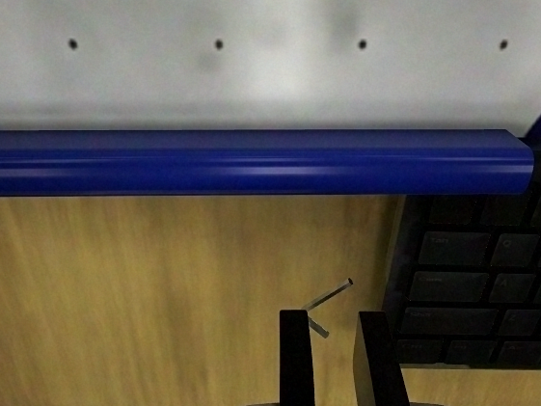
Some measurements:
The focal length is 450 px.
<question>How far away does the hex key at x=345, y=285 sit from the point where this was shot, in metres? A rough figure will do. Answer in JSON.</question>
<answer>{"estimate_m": 0.12}</answer>
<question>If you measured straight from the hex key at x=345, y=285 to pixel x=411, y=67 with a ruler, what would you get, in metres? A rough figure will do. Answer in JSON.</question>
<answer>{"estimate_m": 0.06}</answer>
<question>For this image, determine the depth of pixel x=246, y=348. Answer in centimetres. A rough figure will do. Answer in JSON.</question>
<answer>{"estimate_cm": 24}</answer>
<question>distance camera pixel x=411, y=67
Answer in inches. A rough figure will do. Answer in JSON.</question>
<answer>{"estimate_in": 3}</answer>
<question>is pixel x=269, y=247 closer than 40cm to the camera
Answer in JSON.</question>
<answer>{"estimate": true}</answer>
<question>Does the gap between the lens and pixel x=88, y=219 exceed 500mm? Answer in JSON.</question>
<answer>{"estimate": false}</answer>
